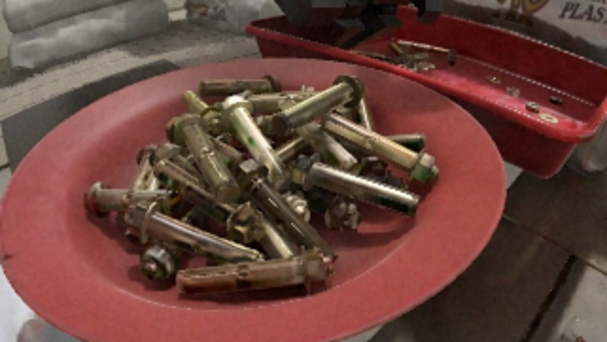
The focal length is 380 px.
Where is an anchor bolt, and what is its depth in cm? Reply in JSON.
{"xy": [242, 118], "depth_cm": 16.8}
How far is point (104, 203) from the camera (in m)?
0.142
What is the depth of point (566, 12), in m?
0.319
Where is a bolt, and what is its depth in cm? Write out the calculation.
Pixel: (354, 136)
Endpoints: (319, 128), (436, 173)
Apparent size = sqrt((436 - 319)**2 + (173 - 128)**2) = 125 px
Real size ~ 5.4 cm
Depth = focal length * real size / apparent size = 380 * 5.4 / 125 = 16.4 cm
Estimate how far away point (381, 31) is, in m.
0.329
